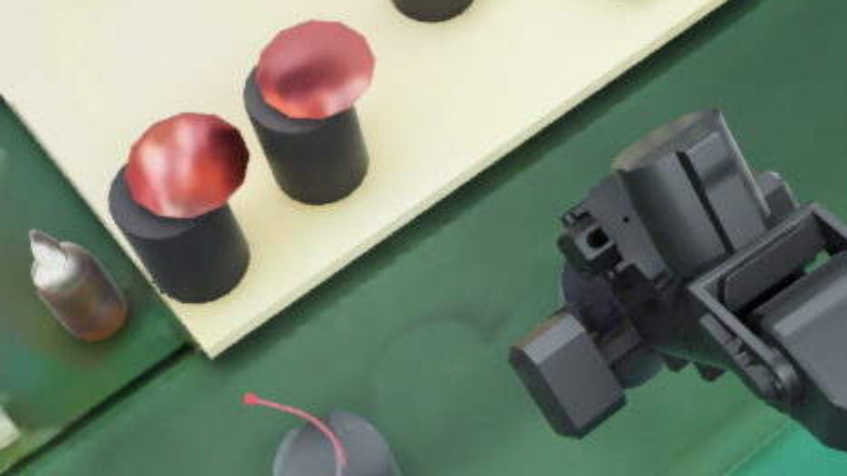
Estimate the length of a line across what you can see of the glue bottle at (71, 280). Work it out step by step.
True size ~ 4.6 cm
Endpoints: (45, 303), (97, 260)
Size in the image = sqrt((97 - 45)**2 + (303 - 260)**2) = 67 px
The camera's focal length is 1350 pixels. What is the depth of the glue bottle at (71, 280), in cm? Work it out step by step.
Depth = focal length * true size / size in the image = 1350 * 4.6 / 67 = 92.7 cm
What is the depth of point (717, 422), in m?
0.98
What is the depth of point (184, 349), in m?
0.99
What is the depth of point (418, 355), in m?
1.01
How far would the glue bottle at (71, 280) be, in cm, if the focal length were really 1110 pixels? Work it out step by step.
Depth = focal length * true size / size in the image = 1110 * 4.6 / 67 = 76.2 cm
